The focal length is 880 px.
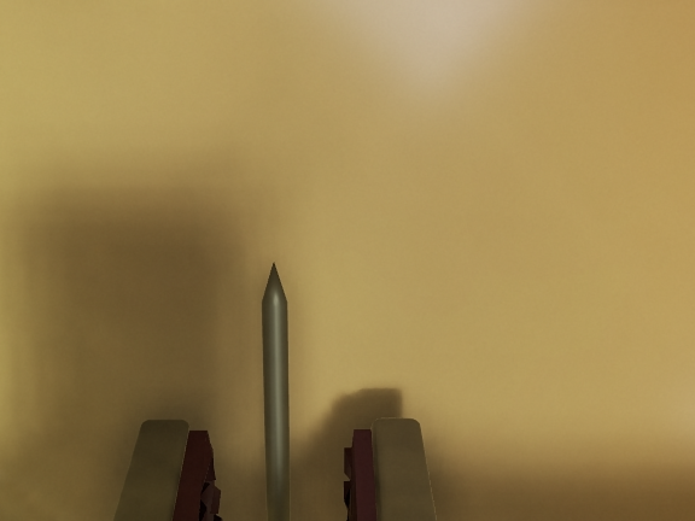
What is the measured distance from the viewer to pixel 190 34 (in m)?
0.091

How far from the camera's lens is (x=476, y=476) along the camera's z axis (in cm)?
11.1

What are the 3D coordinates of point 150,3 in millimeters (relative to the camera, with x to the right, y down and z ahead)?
(-20, -27, 90)

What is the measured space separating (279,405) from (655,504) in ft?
0.166

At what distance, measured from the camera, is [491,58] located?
93 millimetres

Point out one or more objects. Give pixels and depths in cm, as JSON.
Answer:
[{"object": "grey nail", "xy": [270, 379], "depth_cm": 10.2}]

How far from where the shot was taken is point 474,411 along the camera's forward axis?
0.353 ft

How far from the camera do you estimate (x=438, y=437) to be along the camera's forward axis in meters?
0.109

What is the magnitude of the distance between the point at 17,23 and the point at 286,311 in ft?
0.138

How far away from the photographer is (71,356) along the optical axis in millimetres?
103

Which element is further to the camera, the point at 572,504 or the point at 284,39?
the point at 572,504

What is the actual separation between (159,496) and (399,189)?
0.136 feet

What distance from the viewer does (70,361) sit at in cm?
10.4

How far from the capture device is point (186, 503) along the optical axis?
0.088m

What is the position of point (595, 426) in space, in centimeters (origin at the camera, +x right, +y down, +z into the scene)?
(3.1, 2.0, 10.9)

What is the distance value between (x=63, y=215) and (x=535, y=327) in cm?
5.6
